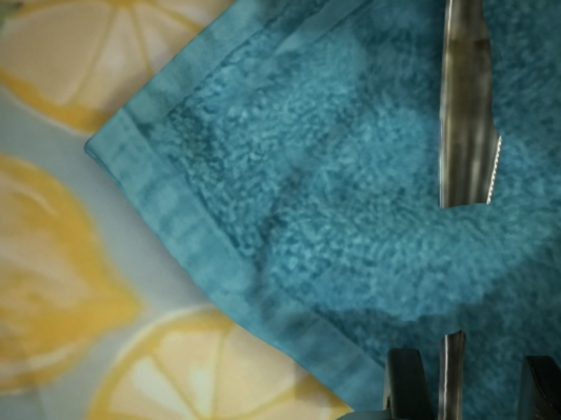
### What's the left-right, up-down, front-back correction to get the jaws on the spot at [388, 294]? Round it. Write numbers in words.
two centimetres left, two centimetres up, one centimetre forward

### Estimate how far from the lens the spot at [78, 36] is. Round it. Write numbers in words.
eighteen centimetres

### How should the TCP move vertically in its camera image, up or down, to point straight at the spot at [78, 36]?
up

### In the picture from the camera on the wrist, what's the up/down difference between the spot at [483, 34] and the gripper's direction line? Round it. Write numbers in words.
eight centimetres up

